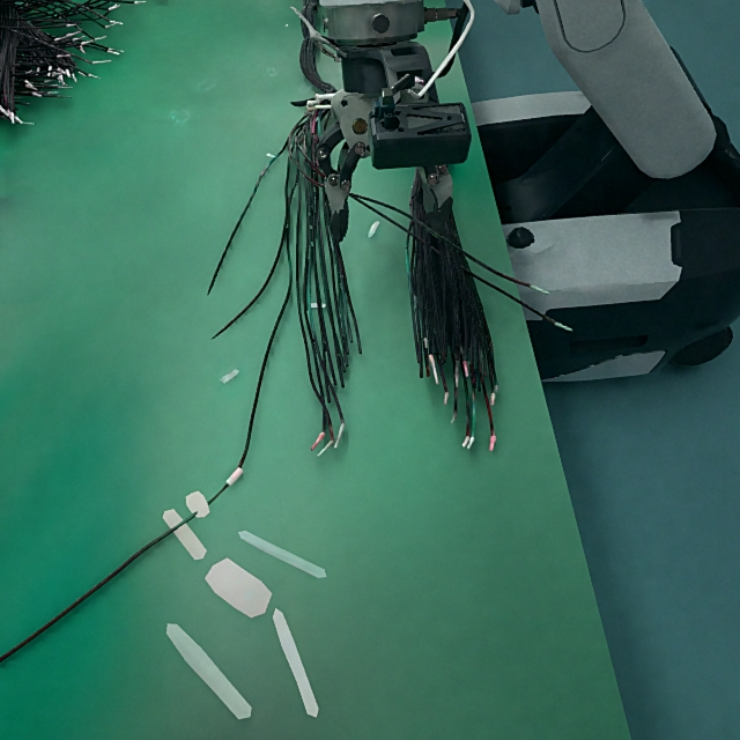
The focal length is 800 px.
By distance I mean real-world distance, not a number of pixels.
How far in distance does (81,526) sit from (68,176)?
1.511ft

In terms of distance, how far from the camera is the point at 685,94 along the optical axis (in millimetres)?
1293

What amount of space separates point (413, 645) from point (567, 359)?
103.1 cm

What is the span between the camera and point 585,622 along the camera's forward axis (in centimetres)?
58.5

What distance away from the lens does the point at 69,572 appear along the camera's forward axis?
61.7 cm

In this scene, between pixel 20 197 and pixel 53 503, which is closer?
pixel 53 503

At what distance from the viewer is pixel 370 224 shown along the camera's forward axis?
858 millimetres

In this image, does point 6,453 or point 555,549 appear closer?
point 555,549

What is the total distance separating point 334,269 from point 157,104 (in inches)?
14.86

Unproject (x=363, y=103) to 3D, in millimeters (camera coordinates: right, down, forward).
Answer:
(-5, -206, 620)

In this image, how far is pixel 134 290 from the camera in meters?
0.804

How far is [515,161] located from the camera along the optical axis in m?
1.694

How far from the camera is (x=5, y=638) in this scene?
586 millimetres

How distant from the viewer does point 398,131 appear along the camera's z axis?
1.759ft

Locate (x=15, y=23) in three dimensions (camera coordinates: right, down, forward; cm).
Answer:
(-46.7, -45.7, 105.5)

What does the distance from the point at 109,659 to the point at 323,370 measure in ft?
0.965

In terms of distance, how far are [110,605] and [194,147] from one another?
0.562m

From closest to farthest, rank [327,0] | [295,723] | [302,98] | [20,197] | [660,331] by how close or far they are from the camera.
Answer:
[295,723]
[327,0]
[20,197]
[302,98]
[660,331]

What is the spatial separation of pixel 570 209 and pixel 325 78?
2.199 ft

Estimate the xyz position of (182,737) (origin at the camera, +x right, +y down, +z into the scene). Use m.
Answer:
(-0.127, 0.248, 0.542)

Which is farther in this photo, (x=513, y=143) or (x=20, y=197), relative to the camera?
(x=513, y=143)

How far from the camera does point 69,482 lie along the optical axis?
26.27 inches

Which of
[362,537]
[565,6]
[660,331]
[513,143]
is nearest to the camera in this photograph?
[362,537]
